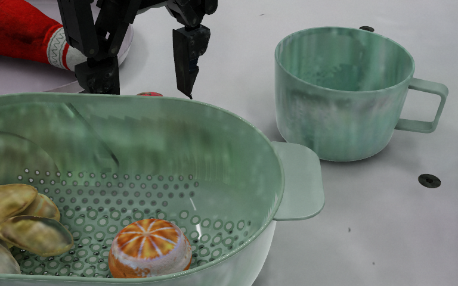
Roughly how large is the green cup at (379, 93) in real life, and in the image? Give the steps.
Real size ≈ 14.9 cm
Opposite edges: (274, 93), (448, 93)
Apparent size = 448 − 274 = 174 px
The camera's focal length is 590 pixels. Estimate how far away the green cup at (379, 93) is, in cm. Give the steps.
Depth = focal length × real size ÷ apparent size = 590 × 14.9 ÷ 174 = 50.5 cm
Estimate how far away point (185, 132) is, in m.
0.453
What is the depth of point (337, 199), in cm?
49.9
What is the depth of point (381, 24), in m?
0.779
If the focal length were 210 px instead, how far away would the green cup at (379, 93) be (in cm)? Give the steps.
Depth = focal length × real size ÷ apparent size = 210 × 14.9 ÷ 174 = 18.0 cm
